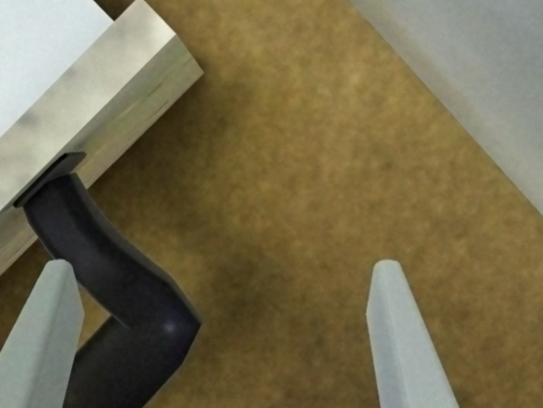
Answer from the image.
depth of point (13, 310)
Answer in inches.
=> 15.3 inches.
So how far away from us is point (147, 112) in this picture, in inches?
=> 12.4 inches.
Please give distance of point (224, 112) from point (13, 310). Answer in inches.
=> 6.7 inches.
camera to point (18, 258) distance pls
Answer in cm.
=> 38.4 centimetres.
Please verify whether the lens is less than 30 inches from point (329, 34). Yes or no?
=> Yes.
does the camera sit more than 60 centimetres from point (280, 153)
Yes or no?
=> No.
